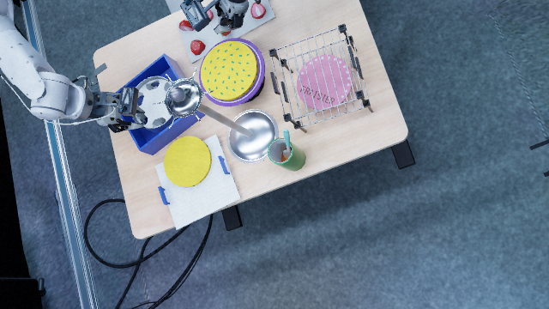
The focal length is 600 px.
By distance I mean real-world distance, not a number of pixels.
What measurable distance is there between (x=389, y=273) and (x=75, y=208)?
50.80 inches

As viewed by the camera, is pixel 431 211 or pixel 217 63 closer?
pixel 217 63

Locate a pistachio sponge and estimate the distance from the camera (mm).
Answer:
[226, 82], 1545 mm

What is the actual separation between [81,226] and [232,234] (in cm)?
66.4

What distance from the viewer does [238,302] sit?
2162 millimetres

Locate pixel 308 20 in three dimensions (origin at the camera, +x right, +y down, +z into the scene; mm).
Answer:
(90, -357, 1609)

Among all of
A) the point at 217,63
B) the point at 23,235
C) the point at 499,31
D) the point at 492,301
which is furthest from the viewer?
the point at 23,235

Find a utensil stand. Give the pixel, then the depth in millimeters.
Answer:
(256, 124), 1586 millimeters

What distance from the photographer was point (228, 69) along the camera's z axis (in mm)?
1551

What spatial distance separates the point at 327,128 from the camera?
5.041 feet

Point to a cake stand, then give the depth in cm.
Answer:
(252, 94), 152.9 cm

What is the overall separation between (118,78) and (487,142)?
46.82 inches

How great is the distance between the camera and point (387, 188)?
2.06 metres

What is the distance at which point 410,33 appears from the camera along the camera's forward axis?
214.0cm

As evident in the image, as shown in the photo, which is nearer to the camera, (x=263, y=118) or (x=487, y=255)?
(x=263, y=118)

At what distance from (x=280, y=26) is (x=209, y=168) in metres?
0.43

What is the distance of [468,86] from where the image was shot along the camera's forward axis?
80.17 inches

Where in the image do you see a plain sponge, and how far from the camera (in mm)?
[190, 172], 1621 mm

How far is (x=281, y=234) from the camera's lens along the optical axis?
2157mm

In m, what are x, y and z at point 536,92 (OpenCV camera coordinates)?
(0.850, -0.202, 1.960)

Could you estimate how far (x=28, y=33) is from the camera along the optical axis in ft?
8.88

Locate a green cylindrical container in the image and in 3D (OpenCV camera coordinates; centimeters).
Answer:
[299, 157], at (6.2, 0.7, 149.1)

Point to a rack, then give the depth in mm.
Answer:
(273, 54), 1448 mm
